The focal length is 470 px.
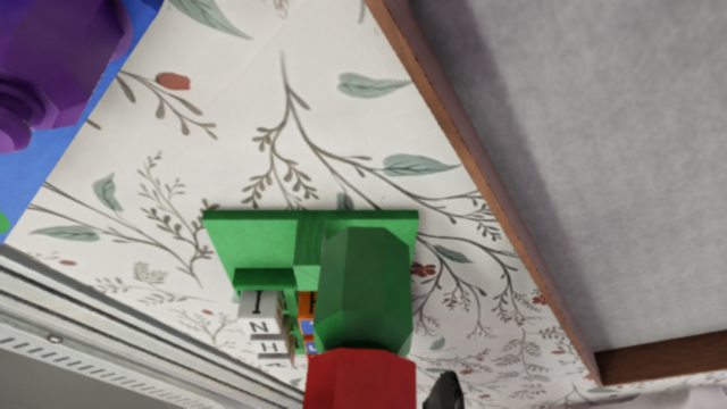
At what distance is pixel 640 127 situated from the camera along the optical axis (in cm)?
17.1

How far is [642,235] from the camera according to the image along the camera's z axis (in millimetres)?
228

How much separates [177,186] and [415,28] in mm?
130

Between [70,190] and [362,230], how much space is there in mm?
161

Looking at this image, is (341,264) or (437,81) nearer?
(341,264)

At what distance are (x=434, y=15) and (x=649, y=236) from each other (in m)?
0.17

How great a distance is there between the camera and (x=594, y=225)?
8.71 inches

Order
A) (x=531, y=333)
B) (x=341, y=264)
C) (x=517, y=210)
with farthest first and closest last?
(x=531, y=333), (x=517, y=210), (x=341, y=264)

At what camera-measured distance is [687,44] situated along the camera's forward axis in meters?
0.14

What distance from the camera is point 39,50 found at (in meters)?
0.09

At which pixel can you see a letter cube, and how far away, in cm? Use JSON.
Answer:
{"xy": [257, 319], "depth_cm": 23.8}

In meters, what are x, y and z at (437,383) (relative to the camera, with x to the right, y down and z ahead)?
(0.034, 0.081, 0.213)

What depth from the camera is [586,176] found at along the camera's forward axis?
0.19 m

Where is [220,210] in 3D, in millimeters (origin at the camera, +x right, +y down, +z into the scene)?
(-66, 3, 218)

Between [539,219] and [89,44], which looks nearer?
[89,44]

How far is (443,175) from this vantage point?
20.1cm

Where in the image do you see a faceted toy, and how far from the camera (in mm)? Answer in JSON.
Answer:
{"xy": [365, 261], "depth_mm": 108}

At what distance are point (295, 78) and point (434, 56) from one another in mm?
48

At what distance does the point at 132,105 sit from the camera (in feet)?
0.56
